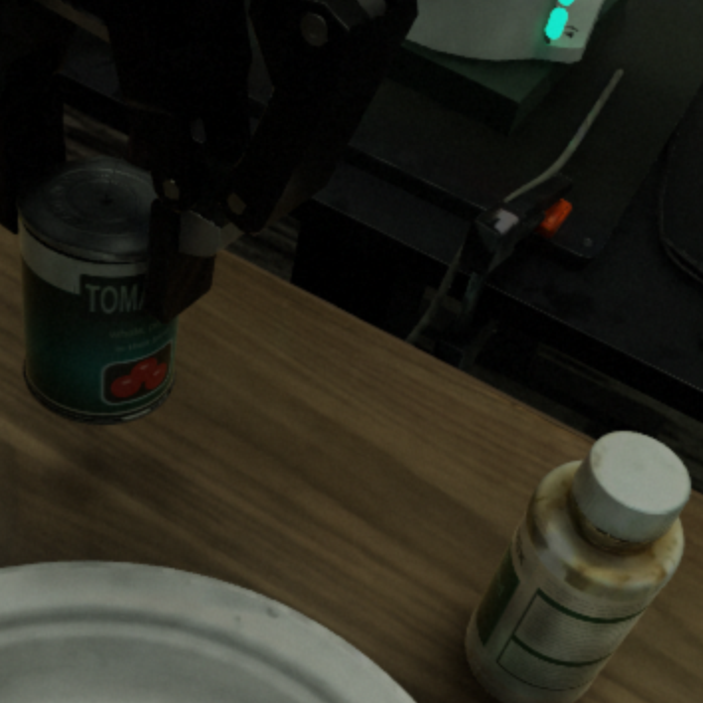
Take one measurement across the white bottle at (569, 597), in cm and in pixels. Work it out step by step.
Real size: about 4.1 cm
Edge pixels: (500, 558), (629, 631)
Size in the image = sqrt((629 - 500)^2 + (631 - 558)^2) = 148 px
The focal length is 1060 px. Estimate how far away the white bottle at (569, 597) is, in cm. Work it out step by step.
Distance = focal length * real size / size in the image = 1060 * 4.1 / 148 = 29.4 cm
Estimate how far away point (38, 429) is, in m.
0.36
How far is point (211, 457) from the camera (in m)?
0.36
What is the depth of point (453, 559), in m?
0.36
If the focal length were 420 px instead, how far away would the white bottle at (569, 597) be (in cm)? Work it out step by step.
Distance = focal length * real size / size in the image = 420 * 4.1 / 148 = 11.6 cm
